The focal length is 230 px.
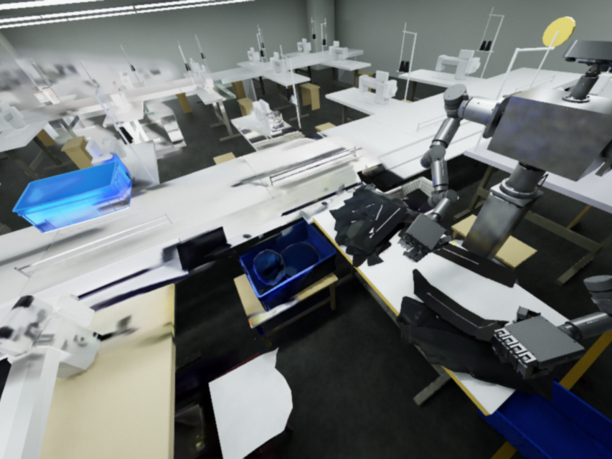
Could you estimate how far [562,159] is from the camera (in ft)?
2.600

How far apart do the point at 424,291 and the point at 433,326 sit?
0.161m

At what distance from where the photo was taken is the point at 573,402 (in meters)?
1.158

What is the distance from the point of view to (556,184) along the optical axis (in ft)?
4.996

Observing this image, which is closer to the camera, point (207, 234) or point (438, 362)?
point (438, 362)

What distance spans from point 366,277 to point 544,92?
3.357 ft

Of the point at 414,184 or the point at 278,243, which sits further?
the point at 414,184

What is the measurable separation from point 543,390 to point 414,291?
49.8 cm

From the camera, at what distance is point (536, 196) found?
0.982 meters

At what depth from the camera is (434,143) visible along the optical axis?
113.8 centimetres

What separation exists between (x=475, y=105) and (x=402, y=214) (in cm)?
62.4

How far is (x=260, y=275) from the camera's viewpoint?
1.436 meters

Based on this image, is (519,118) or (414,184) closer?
(519,118)

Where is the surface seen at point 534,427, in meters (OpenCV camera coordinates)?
(1.242, 1.084, 1.217)

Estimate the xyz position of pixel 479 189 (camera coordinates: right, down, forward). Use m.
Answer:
(1.699, -0.387, 2.203)

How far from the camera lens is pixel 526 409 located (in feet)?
4.170

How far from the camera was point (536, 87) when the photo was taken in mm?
885
